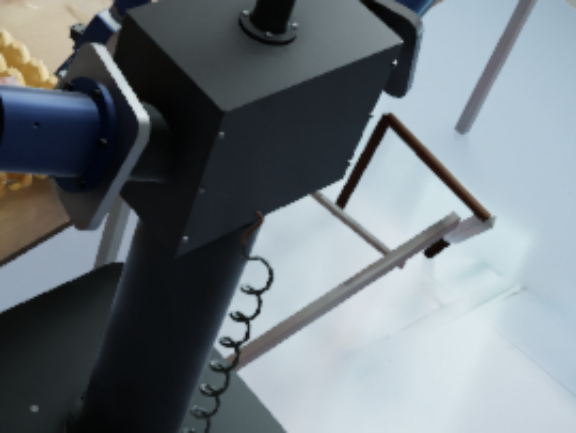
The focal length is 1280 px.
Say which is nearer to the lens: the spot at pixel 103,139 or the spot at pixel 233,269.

That's the spot at pixel 103,139.

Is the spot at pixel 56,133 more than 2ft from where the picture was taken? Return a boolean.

True

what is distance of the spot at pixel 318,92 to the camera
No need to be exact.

Maybe 5ft.

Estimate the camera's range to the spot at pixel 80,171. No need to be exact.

Roughly 5ft from the viewpoint.

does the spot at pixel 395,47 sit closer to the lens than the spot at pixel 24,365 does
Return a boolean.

True

